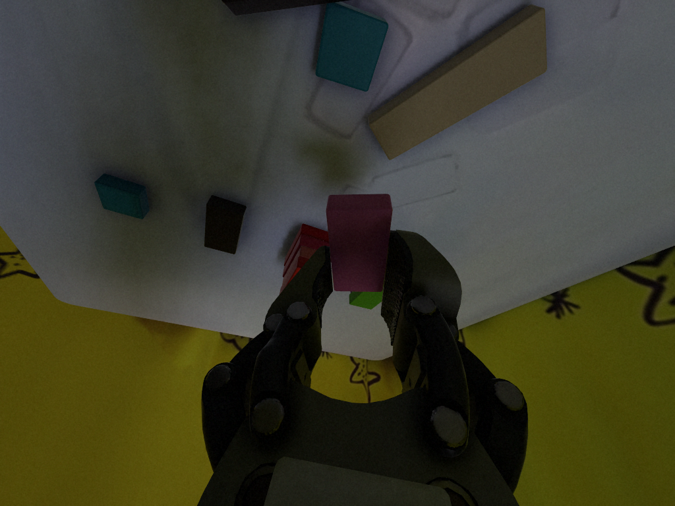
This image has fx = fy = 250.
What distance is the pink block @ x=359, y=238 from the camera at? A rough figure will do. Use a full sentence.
The pink block @ x=359, y=238 sits 12cm from the camera.
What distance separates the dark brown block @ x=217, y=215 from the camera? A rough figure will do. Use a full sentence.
The camera sees the dark brown block @ x=217, y=215 at a depth of 21cm.
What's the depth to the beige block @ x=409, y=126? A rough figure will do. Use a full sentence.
The beige block @ x=409, y=126 appears at a camera distance of 15cm.
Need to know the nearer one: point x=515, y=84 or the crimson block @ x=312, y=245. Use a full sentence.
Of point x=515, y=84 and the crimson block @ x=312, y=245, nearest the camera position is point x=515, y=84.
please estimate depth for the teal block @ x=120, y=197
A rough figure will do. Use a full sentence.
Relative to the camera, the teal block @ x=120, y=197 sits at a depth of 20cm.
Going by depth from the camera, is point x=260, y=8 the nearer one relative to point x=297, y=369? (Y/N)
N
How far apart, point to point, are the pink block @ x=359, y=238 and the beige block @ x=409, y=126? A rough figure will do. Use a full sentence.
distance from the pink block @ x=359, y=238 to the beige block @ x=409, y=126 is roughly 8cm
